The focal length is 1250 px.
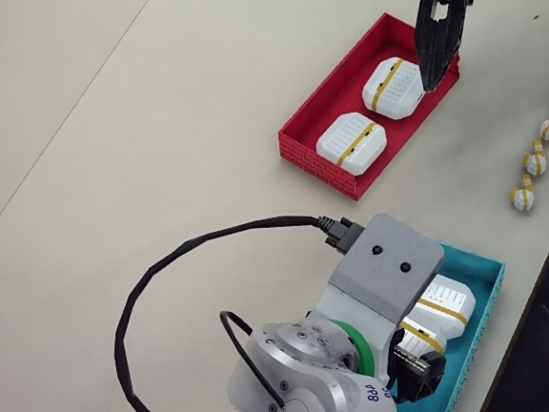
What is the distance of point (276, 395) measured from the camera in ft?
2.115

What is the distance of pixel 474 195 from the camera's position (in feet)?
3.164

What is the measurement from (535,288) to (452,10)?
0.211 m

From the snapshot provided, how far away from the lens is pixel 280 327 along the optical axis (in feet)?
2.220

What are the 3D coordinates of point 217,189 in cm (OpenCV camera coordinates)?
(-4.5, -1.3, 98.4)

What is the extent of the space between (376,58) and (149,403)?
0.347 meters

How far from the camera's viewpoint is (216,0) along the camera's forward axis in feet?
3.566

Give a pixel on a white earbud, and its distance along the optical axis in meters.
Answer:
(536, 163), 0.959 meters

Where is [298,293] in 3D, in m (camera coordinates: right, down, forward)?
(0.018, 0.065, 0.930)

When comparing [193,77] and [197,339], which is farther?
[193,77]

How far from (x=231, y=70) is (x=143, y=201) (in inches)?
5.64

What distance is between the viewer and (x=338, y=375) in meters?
0.639

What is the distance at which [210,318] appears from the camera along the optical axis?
36.39 inches

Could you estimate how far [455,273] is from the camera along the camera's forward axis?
0.927m

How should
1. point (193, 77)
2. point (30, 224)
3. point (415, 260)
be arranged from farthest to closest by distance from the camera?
point (193, 77)
point (30, 224)
point (415, 260)

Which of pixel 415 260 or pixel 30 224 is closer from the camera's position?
pixel 415 260

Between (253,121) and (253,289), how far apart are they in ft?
0.505

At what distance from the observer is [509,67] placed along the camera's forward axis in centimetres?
102.7

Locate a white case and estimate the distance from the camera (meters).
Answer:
(396,81), 0.998 meters
